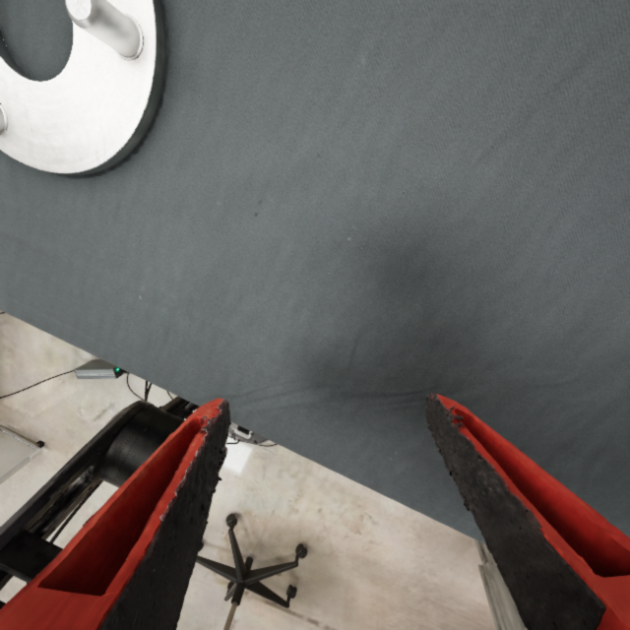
Prompt: how far apart the swivel chair @ <230, 522> and pixel <622, 475>
(A) 46.6 inches (B) 112.1 inches (C) 72.3 inches (D) 173.9 inches
Response: (C)

Prompt: how far apart pixel <121, 258> and pixel <50, 522>
(A) 10.8 inches (B) 25.5 inches (C) 39.0 inches (D) 16.6 inches
Response: (D)

Prompt: how far apart pixel <409, 210> and pixel <64, 377>
(A) 74.9 inches (B) 171.8 inches (C) 113.5 inches (D) 260.3 inches
Response: (A)

Prompt: how far apart pixel <435, 389> and pixel <548, 239>
(A) 0.9 inches (B) 1.9 inches (C) 4.0 inches
Response: (C)

Prompt: For my depth test, please say which of the swivel chair @ <230, 522> and pixel <435, 389> is the farther object.
(A) the swivel chair @ <230, 522> (B) pixel <435, 389>
Response: (A)

Prompt: Give me the depth of pixel <64, 377>.
(A) 35.4 inches (B) 58.0 inches (C) 21.6 inches (D) 13.2 inches
Response: (B)

Prompt: Estimate depth: pixel <121, 258>.
(A) 20.5 inches (B) 7.4 inches (C) 12.3 inches (D) 34.2 inches
Response: (B)

